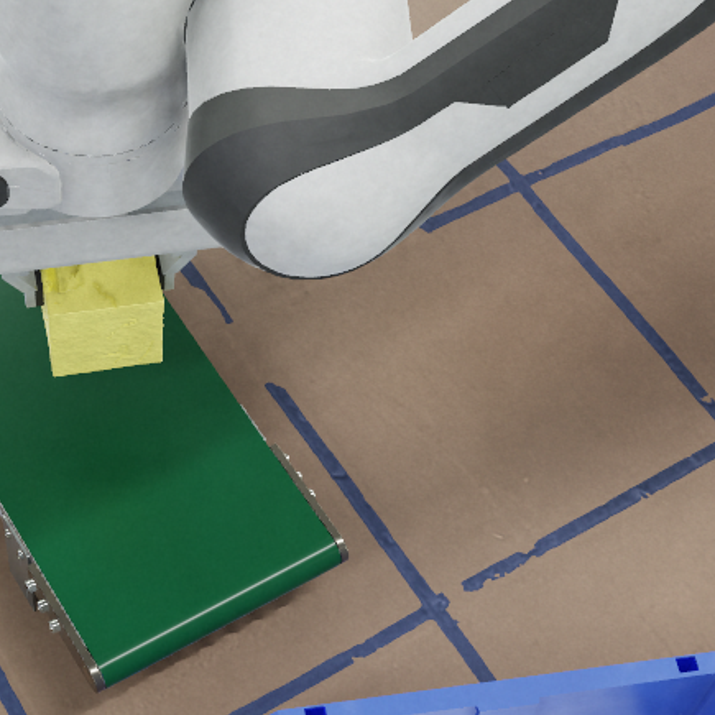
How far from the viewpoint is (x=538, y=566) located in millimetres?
1064

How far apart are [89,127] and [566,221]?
52.9 cm

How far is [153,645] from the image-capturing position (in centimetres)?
93.7

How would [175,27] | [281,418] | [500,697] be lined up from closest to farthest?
[175,27]
[500,697]
[281,418]

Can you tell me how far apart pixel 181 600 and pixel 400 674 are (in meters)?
0.146

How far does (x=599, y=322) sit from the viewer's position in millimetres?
1172

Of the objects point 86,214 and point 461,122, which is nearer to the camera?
point 461,122

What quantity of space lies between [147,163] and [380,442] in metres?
0.361

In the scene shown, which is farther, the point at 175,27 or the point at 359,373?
the point at 359,373

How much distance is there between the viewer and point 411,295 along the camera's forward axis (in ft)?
3.837

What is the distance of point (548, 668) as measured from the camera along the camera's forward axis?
1.027 m

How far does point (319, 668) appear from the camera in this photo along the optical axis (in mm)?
1013

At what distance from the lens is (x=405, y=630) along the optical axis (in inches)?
40.60

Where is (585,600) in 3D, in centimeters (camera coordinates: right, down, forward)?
(13.7, 14.6, 105.4)

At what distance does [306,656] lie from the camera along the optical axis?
40.00 inches

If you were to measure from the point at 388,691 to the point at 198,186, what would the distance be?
0.418 meters

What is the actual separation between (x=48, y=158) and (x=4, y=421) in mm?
267

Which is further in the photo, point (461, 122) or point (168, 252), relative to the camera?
point (168, 252)

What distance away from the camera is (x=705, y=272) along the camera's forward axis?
1.205 m

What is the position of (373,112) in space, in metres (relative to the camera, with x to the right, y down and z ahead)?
(0.006, -0.092, 0.659)

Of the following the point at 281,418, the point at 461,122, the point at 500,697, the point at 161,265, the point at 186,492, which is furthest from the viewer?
the point at 281,418

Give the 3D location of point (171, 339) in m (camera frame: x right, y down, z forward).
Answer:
(-0.111, -0.011, 1.045)

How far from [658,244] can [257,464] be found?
0.366 m
